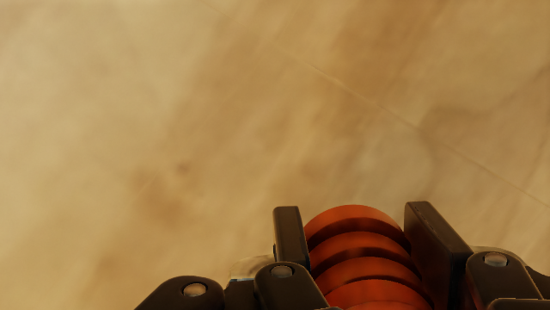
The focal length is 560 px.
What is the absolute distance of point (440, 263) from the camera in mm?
138

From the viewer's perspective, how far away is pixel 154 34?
0.193m

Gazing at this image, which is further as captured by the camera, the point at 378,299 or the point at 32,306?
the point at 32,306

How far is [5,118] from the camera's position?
0.650 feet

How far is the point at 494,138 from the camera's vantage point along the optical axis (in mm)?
213

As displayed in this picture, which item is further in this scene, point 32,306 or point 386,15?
point 32,306

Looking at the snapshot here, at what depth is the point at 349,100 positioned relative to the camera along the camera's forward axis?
0.672 feet

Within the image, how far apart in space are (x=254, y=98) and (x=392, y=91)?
50 mm

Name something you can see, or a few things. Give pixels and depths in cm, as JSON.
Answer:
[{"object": "orange disc", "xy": [376, 224], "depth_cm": 15.8}]

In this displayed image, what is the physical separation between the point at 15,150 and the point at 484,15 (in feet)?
0.569

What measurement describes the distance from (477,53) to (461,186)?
5.1cm

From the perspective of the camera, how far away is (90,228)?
0.213m

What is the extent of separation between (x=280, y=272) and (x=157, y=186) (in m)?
0.102

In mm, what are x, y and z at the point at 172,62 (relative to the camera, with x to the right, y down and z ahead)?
(-36, -32, 196)

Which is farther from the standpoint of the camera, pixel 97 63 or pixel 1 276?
pixel 1 276

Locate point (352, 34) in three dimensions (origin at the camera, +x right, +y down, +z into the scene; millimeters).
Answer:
(27, -42, 198)

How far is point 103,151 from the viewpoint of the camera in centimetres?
20.4

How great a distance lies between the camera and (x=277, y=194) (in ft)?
0.702
